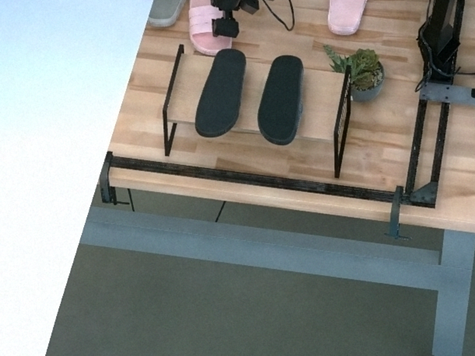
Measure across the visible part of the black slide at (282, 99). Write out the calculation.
Real span ≈ 9.5 cm
Edges: (262, 94), (302, 104)
Span in pixels = √((302 - 262)² + (104 - 94)²) = 41 px
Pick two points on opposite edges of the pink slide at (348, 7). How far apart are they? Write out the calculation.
Real span ≈ 8.4 cm
Edges: (329, 6), (363, 9)
Span in pixels = √((363 - 329)² + (9 - 6)²) = 34 px
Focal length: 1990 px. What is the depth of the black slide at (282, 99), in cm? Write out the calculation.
Depth = focal length · real span / span in pixels = 1990 · 9.5 / 41 = 461.1 cm
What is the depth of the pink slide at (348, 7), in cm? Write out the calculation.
Depth = focal length · real span / span in pixels = 1990 · 8.4 / 34 = 491.6 cm
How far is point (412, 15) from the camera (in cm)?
491.8
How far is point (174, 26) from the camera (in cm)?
490.1
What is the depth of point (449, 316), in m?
4.99
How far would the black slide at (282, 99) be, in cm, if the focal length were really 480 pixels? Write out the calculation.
Depth = focal length · real span / span in pixels = 480 · 9.5 / 41 = 111.2 cm
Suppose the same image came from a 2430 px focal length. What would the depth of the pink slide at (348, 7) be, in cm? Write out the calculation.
Depth = focal length · real span / span in pixels = 2430 · 8.4 / 34 = 600.4 cm
